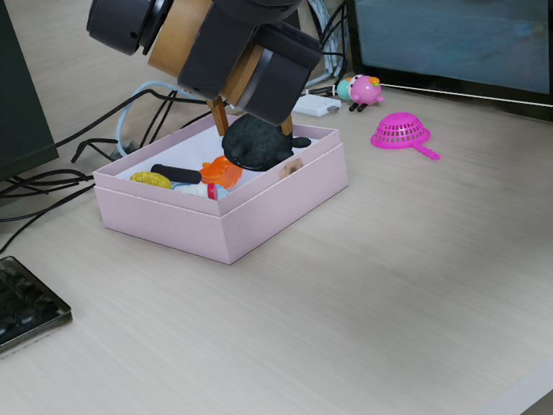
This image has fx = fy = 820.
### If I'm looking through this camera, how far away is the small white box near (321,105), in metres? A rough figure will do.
1.17 metres or so.

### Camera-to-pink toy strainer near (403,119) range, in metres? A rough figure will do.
Looks like 1.02 metres.

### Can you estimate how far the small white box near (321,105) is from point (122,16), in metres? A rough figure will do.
Best guess: 0.68 metres.

